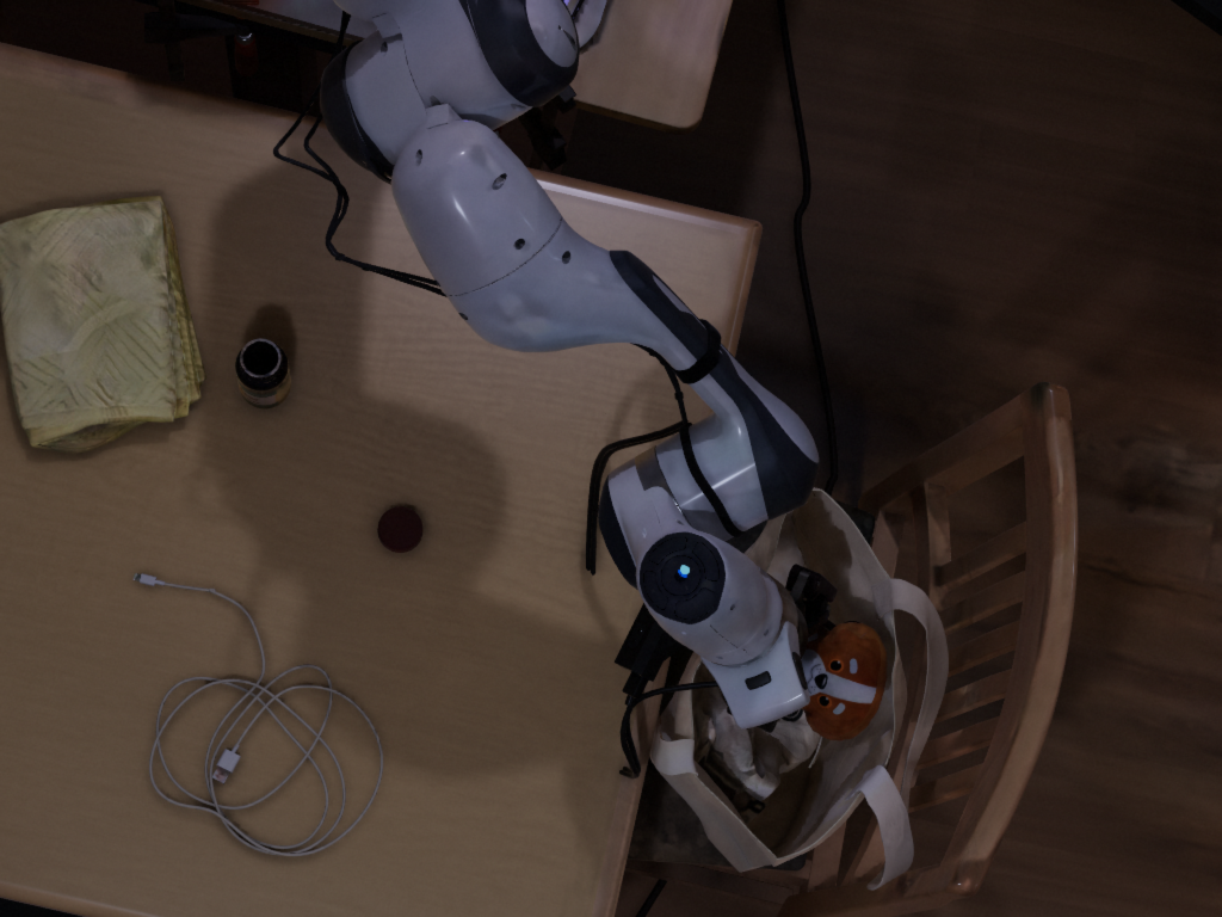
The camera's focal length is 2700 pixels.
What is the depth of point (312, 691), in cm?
238.6
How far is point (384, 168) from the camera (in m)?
2.124
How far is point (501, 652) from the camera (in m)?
2.408
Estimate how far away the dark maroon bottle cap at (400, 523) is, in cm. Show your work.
Physical size ~ 4.2 cm
Endpoints: (400, 506), (400, 552)
Size in pixels = 552 - 506 = 46 px
Distance = focal length * physical size / size in pixels = 2700 * 4.2 / 46 = 246.5 cm
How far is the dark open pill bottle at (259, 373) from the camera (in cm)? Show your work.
Physical size ~ 4.6 cm
Endpoints: (237, 377), (289, 369)
Size in pixels = sqrt((289 - 237)**2 + (377 - 369)**2) = 53 px
Distance = focal length * physical size / size in pixels = 2700 * 4.6 / 53 = 234.3 cm
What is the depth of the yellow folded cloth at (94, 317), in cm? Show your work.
Physical size ~ 21.3 cm
Endpoints: (70, 207), (120, 436)
Size in pixels = sqrt((120 - 70)**2 + (436 - 207)**2) = 234 px
Distance = focal length * physical size / size in pixels = 2700 * 21.3 / 234 = 245.8 cm
